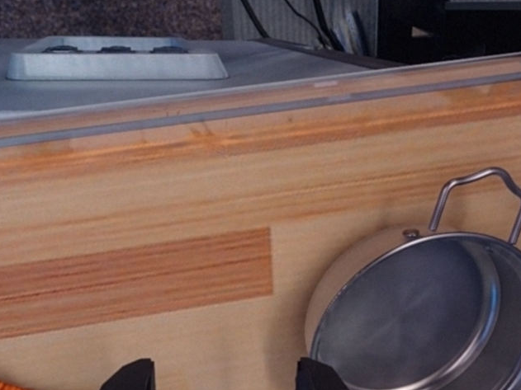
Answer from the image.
Quick one: fingertip distance to pixel [163, 304]?
Answer:
5.3 cm
Should you shift left or right to be lined up with pixel [430, 142]?
Answer:
right
How far in the gripper's pointing direction does pixel [430, 142] lie beyond the fingertips?
Answer:
6.3 cm
